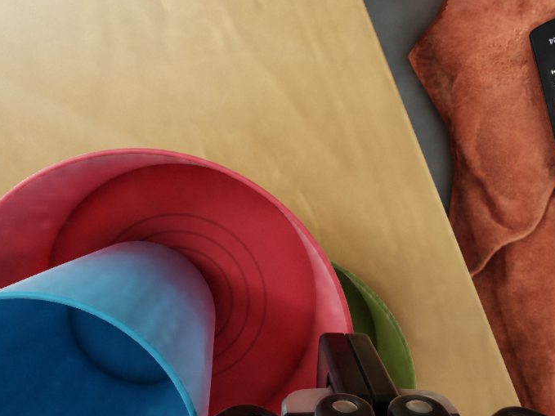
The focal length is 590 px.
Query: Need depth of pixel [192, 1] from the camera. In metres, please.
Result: Roughly 0.261 metres
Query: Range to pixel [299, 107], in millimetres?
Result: Roughly 266 millimetres
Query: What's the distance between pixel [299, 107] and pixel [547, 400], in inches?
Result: Roughly 14.2 inches
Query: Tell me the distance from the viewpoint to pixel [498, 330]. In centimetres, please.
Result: Roughly 48.3 centimetres
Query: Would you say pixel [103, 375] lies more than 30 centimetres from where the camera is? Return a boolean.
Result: False
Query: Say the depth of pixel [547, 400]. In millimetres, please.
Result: Roughly 485 millimetres
